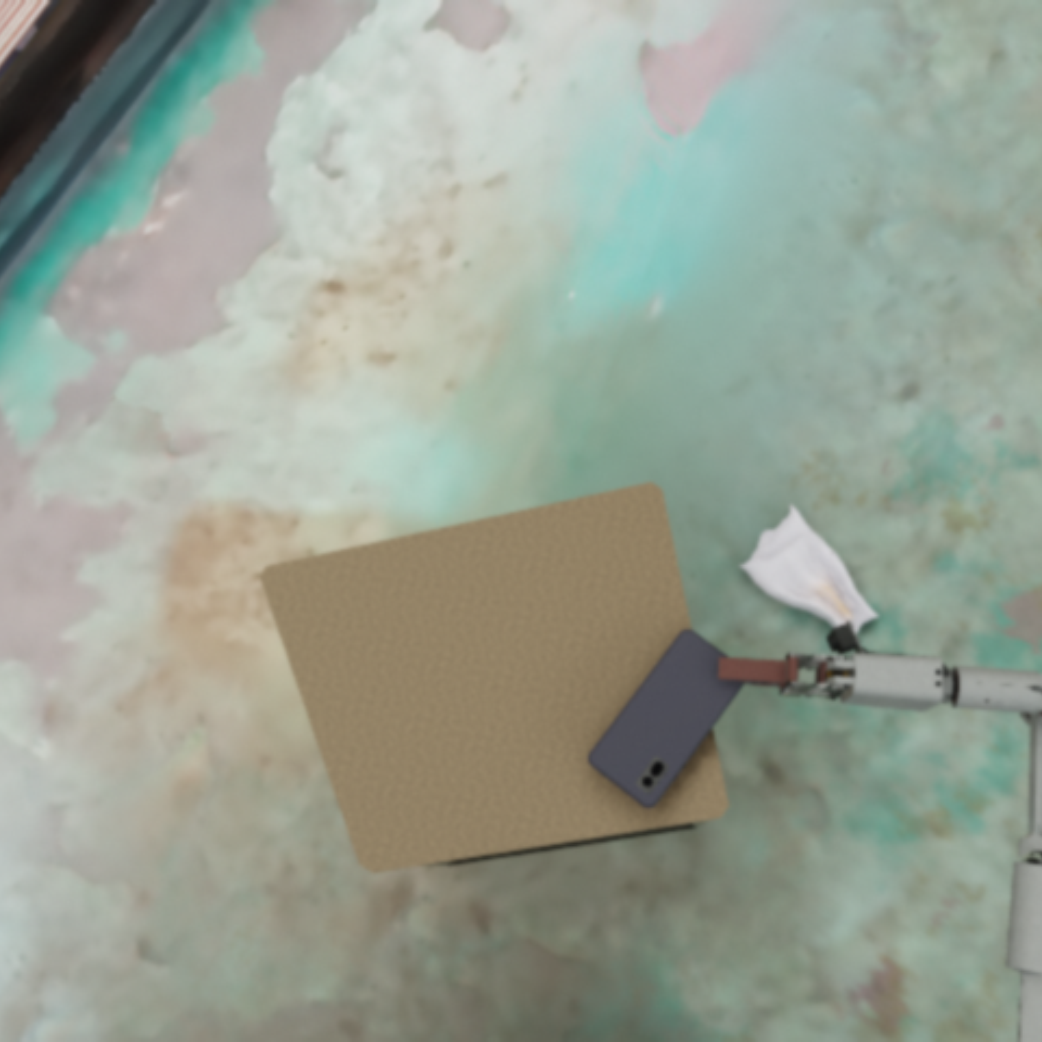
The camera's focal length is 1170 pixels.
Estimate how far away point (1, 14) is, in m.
1.694
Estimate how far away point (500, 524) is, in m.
1.234
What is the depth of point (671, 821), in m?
1.138
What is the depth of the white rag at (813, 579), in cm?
173.0
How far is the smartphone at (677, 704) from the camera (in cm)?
113.6
